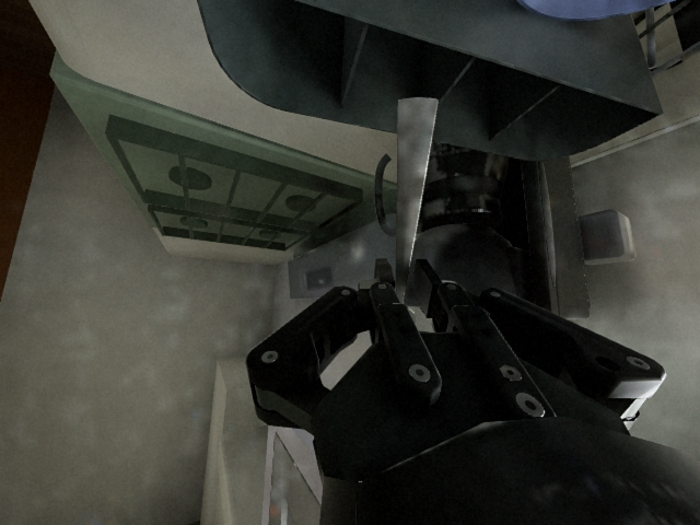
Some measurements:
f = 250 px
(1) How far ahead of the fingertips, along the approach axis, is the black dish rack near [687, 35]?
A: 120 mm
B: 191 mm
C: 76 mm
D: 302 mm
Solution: C: 76 mm
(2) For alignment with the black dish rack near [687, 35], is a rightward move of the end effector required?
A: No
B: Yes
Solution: B: Yes
